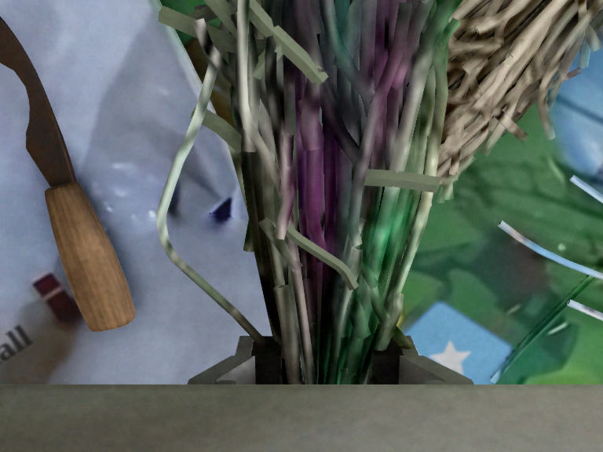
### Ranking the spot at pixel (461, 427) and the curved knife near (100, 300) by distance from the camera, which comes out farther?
Looks like the curved knife near (100, 300).

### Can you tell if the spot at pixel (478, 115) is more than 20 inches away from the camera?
No

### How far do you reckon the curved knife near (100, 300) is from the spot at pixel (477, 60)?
Around 8.3 inches, point to point.

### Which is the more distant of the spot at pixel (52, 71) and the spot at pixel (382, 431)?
I think the spot at pixel (52, 71).

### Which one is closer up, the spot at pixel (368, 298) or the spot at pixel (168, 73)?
The closer one is the spot at pixel (368, 298).

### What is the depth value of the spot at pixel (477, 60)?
Depth: 8.9 inches.

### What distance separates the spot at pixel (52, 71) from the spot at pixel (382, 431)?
About 8.8 inches apart.

